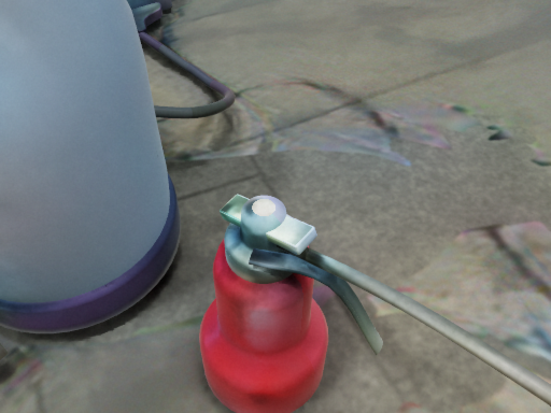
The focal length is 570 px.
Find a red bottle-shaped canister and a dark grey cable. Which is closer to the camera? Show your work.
Red bottle-shaped canister: at (277, 359), depth ≈ 29.7 cm
Dark grey cable: at (180, 111), depth ≈ 42.2 cm
Comparison: 29.7 < 42.2
Closer: red bottle-shaped canister
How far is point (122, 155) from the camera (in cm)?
29.0
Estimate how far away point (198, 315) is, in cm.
37.4
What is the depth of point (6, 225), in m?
0.276
